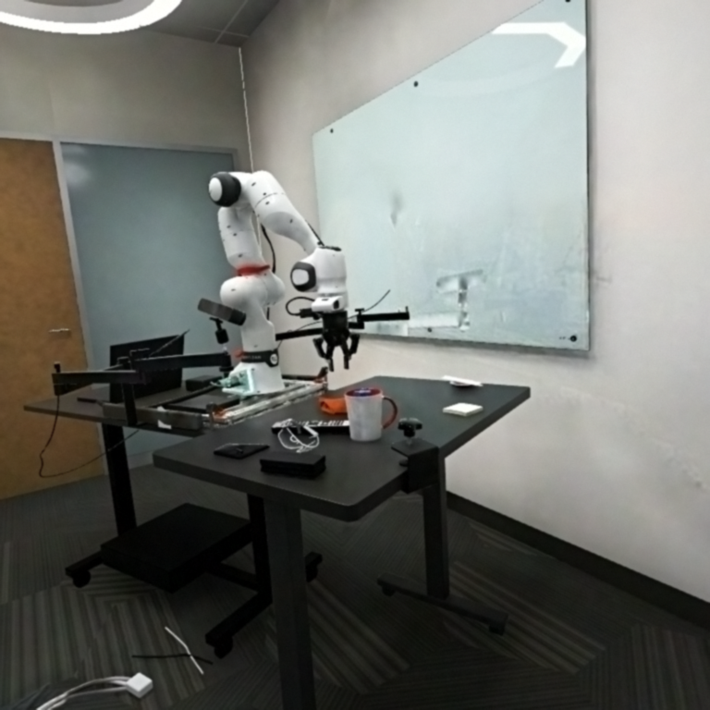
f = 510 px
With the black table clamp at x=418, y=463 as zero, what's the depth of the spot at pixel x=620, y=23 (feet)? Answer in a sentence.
The additional distance from the camera to the spot at pixel x=620, y=23, beyond the black table clamp at x=418, y=463, is 2.0 feet.
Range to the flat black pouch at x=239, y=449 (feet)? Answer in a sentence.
Looking through the camera, the flat black pouch at x=239, y=449 is about 3.7 feet away.
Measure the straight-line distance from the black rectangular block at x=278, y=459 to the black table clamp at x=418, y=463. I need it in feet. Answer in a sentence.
The vector from the black rectangular block at x=278, y=459 to the black table clamp at x=418, y=463 has a length of 0.9 feet.
